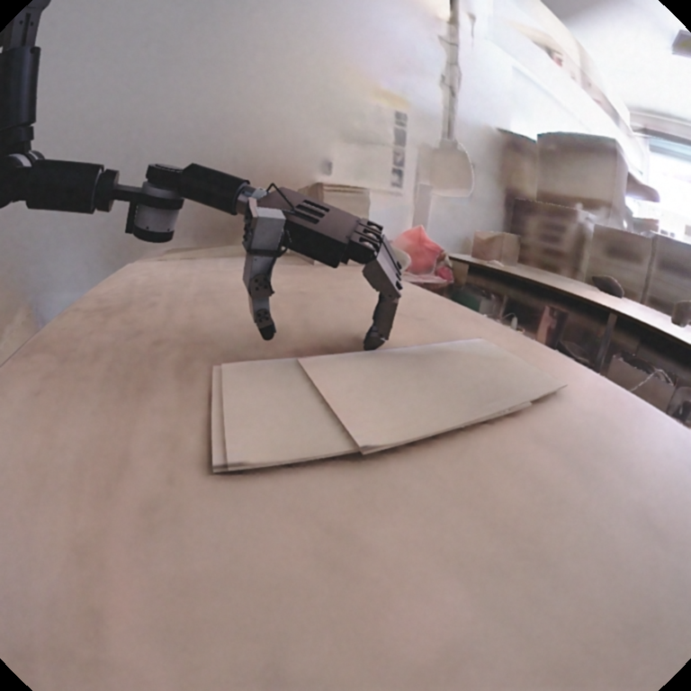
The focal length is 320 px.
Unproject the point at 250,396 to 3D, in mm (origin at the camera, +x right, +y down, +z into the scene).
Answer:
(-91, 49, 296)

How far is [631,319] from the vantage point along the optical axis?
3.140 feet

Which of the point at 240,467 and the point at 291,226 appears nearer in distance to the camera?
the point at 240,467

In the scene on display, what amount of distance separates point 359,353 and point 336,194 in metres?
0.798

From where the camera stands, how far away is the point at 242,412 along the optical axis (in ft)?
0.884

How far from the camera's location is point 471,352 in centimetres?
43.9

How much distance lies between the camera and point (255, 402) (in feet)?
0.940

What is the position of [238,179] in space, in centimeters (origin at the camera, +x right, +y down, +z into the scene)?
(-13.4, -20.9, 35.2)

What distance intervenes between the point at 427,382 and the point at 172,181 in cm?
41.5

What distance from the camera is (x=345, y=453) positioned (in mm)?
241

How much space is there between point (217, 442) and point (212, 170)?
0.333 m

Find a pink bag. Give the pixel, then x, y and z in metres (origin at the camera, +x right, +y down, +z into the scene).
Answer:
(421,253), at (0.463, -0.562, 1.867)

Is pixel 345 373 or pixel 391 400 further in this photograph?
pixel 345 373

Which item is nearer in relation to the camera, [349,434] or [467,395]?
[349,434]

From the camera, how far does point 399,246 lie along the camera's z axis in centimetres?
191.5

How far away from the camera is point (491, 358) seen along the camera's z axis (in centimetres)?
42.2

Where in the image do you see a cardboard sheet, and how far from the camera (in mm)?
(387, 397), 309 mm

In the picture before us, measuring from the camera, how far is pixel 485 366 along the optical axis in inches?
15.52
